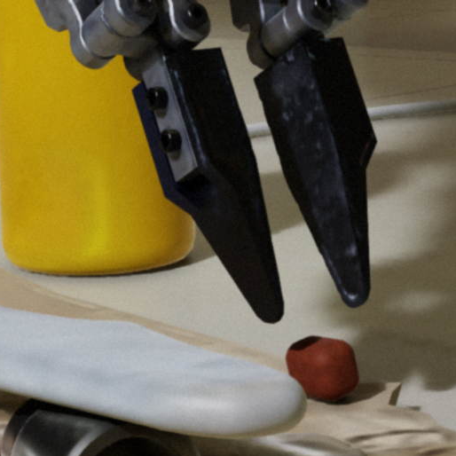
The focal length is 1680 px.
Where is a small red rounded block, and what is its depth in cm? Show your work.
Location: (319, 365)
Edge pixels: (315, 336), (329, 400)
Size in pixels = √((329 − 315)² + (400 − 336)²) = 66 px
Physical size ≈ 1.5 cm
Distance from the camera = focal length × physical size ÷ size in pixels = 1680 × 1.5 ÷ 66 = 38.2 cm
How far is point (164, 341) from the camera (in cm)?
28.6
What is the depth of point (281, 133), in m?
0.387
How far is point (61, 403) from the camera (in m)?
0.274
